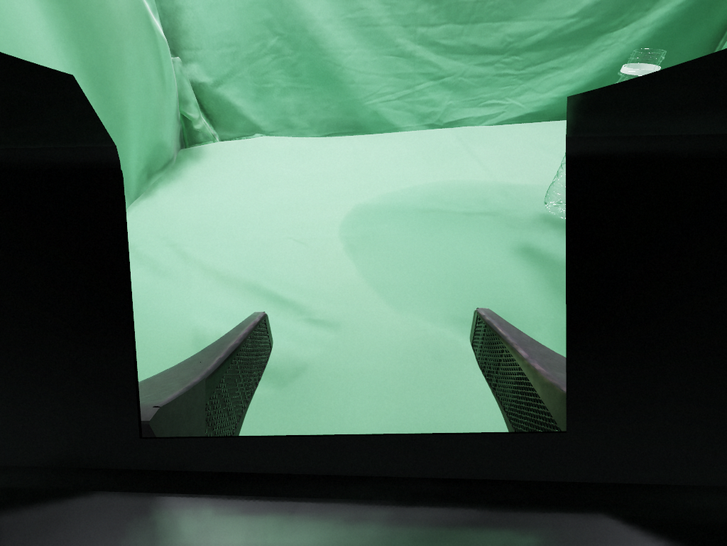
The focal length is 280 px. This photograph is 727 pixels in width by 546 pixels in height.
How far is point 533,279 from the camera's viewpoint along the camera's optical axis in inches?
12.17

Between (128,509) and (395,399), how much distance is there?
22.9 cm

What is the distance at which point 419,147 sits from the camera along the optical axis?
570 mm

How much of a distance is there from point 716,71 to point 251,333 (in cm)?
12.7

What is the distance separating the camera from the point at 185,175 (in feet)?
1.760

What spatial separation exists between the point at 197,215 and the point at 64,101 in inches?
19.51

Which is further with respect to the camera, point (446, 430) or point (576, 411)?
point (446, 430)

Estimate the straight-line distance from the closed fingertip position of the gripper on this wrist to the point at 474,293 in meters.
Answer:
0.199

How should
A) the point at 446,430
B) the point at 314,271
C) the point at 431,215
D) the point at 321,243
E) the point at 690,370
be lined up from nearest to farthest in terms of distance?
the point at 690,370
the point at 446,430
the point at 314,271
the point at 321,243
the point at 431,215

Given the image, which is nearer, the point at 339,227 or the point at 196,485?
the point at 196,485

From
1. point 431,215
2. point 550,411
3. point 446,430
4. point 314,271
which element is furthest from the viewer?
point 431,215

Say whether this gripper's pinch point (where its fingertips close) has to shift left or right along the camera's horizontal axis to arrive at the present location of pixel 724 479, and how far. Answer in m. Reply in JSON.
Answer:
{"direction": "right", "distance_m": 0.020}

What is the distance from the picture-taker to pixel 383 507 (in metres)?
0.020

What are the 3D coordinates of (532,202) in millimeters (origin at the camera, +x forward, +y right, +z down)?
(414, 249, -104)

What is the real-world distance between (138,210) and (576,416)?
1.935 ft

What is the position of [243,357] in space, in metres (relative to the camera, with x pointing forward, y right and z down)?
(0.111, -0.047, 0.033)

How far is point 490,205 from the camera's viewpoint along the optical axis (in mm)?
414

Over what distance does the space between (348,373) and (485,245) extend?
0.233 meters

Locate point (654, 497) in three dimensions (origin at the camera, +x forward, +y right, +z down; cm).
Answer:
(2.0, 2.1, 1.6)

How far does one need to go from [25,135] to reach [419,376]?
0.252 metres

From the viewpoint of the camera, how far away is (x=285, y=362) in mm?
256

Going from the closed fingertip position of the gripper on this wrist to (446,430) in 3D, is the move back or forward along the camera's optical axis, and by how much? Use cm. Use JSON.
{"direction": "forward", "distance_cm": 7.4}

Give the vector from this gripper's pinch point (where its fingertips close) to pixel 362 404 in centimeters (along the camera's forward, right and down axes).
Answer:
(9.0, -0.6, 7.9)

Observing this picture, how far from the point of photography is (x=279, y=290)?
0.317 metres

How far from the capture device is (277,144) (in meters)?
0.599

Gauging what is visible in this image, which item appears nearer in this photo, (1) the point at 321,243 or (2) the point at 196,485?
(2) the point at 196,485

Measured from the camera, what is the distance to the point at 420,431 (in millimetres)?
211
